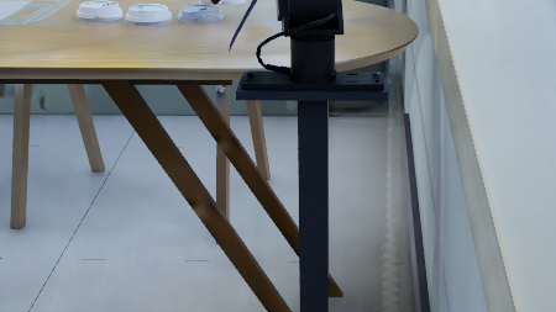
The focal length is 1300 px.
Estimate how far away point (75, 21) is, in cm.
228.2
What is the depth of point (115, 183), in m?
3.265
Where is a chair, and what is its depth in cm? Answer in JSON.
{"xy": [24, 138], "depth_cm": 295.4}
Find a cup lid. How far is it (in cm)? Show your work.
Location: (142, 11)
Opposite edges: (127, 12), (170, 12)
Span in pixels = 170 - 127 = 43 px
Physical span ≈ 7.4 cm
Distance = focal length · physical span / span in pixels = 1300 · 7.4 / 43 = 223.7 cm
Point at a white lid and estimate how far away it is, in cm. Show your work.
Location: (116, 11)
Opposite edges: (79, 9), (120, 9)
Span in pixels = 120 - 79 = 41 px
Physical span ≈ 7.3 cm
Distance = focal length · physical span / span in pixels = 1300 · 7.3 / 41 = 231.5 cm
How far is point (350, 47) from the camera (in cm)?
209.0
